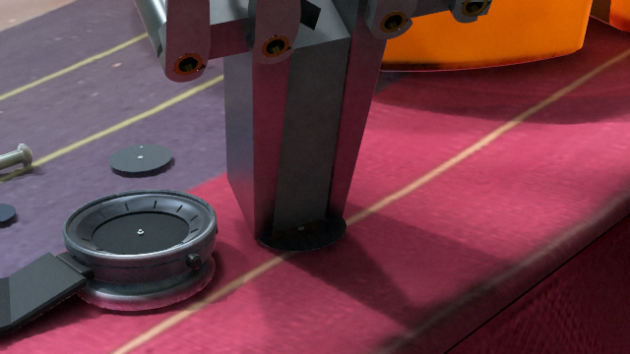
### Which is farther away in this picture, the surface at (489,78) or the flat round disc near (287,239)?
The surface at (489,78), I'd say.

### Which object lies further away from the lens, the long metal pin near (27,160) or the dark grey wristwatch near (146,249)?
The long metal pin, I'd say.

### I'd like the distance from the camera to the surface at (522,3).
It's 47.3 cm away.

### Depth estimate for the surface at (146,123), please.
Around 46.7 cm.

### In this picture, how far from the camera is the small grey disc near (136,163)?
44.1 cm, roughly.

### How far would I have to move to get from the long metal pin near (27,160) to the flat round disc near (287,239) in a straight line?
My estimate is 8.4 cm.

